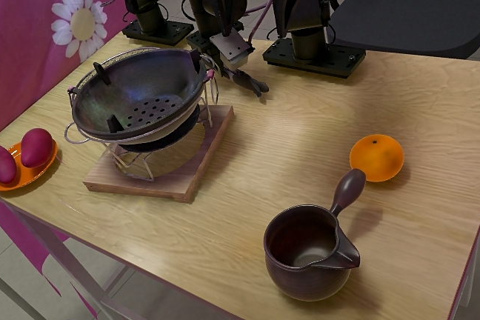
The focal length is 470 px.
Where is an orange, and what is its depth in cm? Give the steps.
Location: (371, 161)
Edges: (349, 157), (403, 157)
Size in the image = 403 − 349 = 54 px
Actual size ≈ 7.4 cm
Depth = focal length × actual size / size in the image = 470 × 7.4 / 54 = 64.4 cm
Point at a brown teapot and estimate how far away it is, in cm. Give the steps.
Location: (304, 263)
Edges: (304, 204), (348, 276)
Size in the image = √((348 − 304)² + (276 − 204)²) = 84 px
Actual size ≈ 10.2 cm
Depth = focal length × actual size / size in the image = 470 × 10.2 / 84 = 57.1 cm
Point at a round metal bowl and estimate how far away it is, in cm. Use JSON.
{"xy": [165, 95], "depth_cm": 86.4}
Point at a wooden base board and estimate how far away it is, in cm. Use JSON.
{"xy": [104, 174], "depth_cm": 84.9}
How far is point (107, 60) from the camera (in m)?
1.19
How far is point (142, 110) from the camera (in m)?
0.85
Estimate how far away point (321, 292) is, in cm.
56.0
